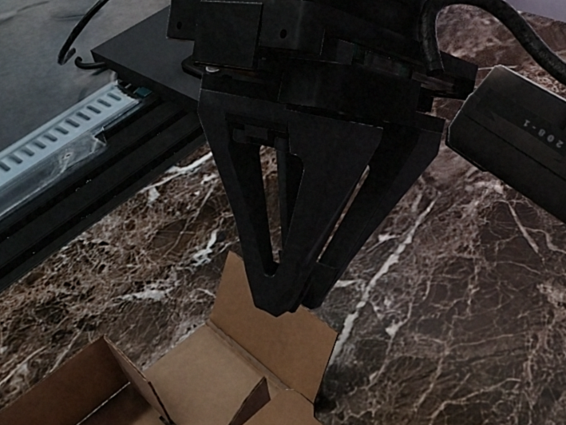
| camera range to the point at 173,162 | 50.4 centimeters |
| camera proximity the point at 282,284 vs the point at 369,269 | the point at 282,284 |
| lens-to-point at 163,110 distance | 55.4 centimeters |
